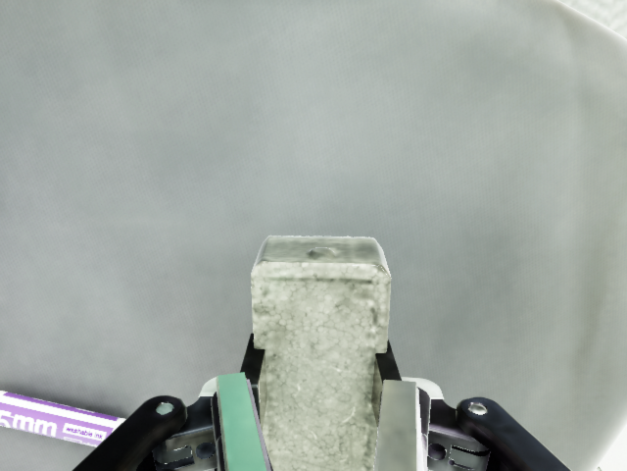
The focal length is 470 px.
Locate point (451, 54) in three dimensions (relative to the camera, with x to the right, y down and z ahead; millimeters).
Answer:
(63, -82, 212)

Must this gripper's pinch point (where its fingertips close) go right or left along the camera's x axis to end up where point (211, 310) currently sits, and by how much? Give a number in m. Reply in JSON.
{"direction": "left", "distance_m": 0.059}

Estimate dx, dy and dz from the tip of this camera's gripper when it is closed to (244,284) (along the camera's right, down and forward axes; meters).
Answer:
(-0.040, -0.021, 0.064)

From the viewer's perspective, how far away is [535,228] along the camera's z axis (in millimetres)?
247

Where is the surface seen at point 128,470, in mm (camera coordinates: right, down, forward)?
(-47, 59, 118)

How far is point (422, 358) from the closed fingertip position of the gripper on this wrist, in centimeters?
10.6

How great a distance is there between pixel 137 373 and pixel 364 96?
0.20 m

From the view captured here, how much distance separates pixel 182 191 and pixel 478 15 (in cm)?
16.2

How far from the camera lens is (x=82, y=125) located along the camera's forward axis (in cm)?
22.5

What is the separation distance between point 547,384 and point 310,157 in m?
0.20

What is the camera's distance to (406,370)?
276mm

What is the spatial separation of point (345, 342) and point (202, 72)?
138 millimetres

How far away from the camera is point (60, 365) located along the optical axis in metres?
0.27

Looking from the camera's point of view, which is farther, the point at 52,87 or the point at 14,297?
the point at 14,297

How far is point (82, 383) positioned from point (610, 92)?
0.32 meters

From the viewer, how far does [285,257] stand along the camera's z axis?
0.545 feet

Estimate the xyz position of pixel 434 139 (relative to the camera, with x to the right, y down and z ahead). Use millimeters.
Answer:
(59, -47, 227)

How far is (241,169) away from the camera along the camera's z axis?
0.23m

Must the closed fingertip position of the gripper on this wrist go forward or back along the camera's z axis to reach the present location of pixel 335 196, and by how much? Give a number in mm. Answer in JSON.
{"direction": "forward", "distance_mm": 47}

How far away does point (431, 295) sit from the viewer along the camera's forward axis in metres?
0.26

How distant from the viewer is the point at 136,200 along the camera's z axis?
0.781ft

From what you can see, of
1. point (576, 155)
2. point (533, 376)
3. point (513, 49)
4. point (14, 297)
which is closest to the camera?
point (513, 49)

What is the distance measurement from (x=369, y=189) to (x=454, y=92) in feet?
0.20

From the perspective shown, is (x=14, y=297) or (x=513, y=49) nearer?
(x=513, y=49)

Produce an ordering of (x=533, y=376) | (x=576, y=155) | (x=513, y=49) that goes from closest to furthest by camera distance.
(x=513, y=49) < (x=576, y=155) < (x=533, y=376)

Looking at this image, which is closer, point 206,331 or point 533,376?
point 206,331

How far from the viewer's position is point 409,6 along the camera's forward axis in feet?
0.67
